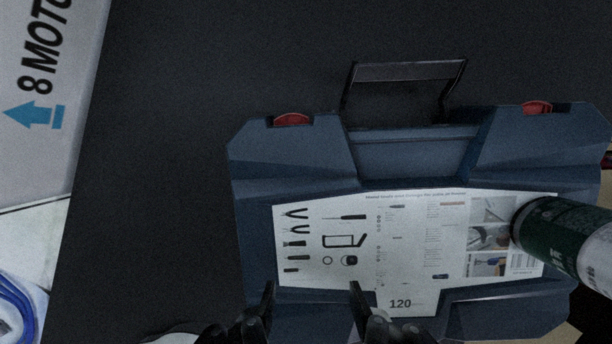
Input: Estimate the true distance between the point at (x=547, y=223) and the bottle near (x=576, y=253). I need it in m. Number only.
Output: 0.028
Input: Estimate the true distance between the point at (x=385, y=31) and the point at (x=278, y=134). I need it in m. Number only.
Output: 0.204
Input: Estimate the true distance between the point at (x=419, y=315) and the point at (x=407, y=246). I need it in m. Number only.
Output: 0.088
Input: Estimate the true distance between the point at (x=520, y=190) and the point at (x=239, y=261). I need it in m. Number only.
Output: 0.365
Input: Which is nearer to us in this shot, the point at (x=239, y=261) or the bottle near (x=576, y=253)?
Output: bottle near (x=576, y=253)
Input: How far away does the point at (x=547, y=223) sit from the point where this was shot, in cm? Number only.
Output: 16.3
